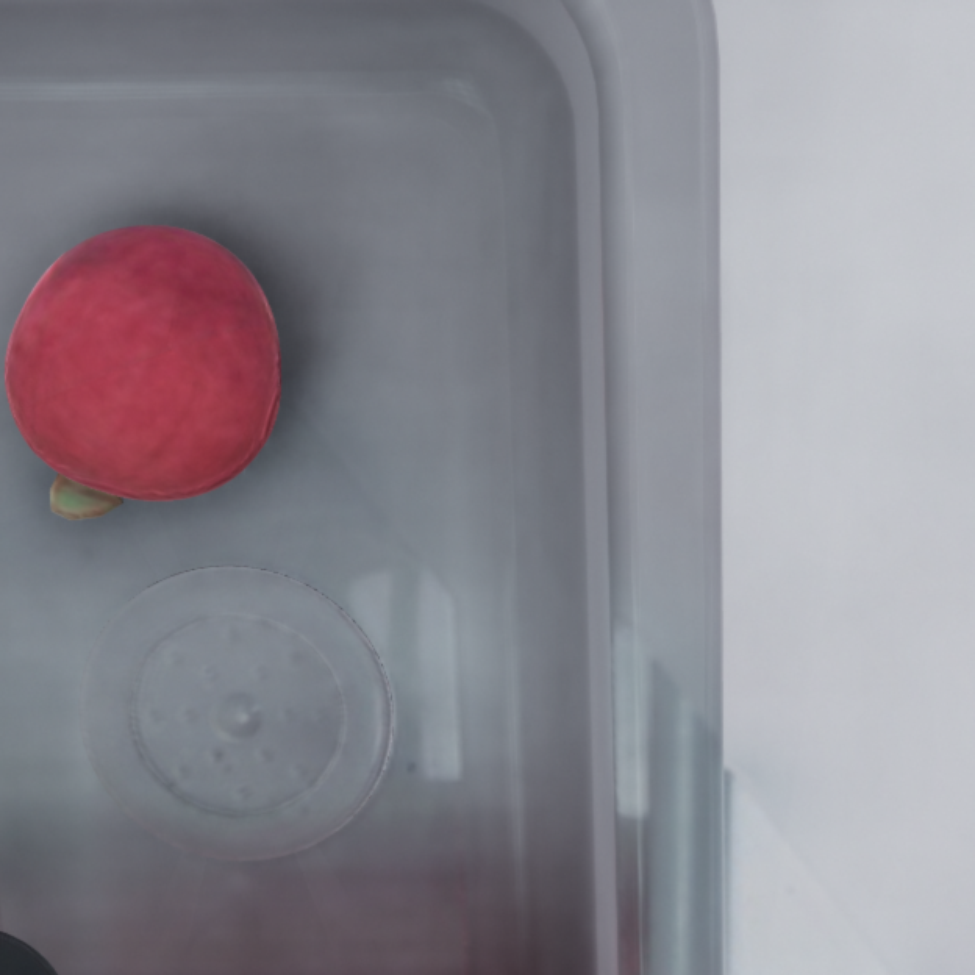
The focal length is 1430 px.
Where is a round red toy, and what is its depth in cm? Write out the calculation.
Location: (91, 371)
Edges: (113, 229), (171, 501)
Size in the image = √((171 − 113)² + (501 − 229)²) = 278 px
True size ≈ 4.6 cm
Depth = focal length × true size ÷ size in the image = 1430 × 4.6 ÷ 278 = 23.7 cm
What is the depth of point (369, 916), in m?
0.296
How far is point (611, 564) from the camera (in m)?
0.217
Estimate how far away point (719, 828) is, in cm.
22.5
